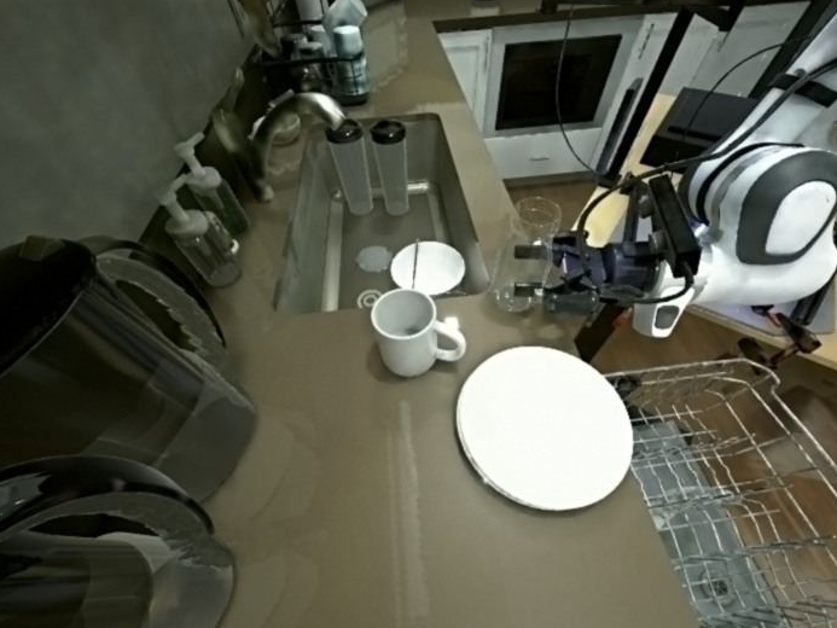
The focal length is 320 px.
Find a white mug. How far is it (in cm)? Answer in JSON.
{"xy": [410, 341], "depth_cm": 38.1}
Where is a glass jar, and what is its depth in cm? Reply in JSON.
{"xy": [532, 228], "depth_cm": 36.7}
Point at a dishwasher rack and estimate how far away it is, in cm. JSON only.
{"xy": [668, 507], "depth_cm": 64.0}
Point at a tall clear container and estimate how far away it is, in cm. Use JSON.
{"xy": [359, 199], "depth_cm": 98.8}
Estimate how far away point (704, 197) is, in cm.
39.7
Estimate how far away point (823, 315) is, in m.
0.708
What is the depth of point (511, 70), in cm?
165.4
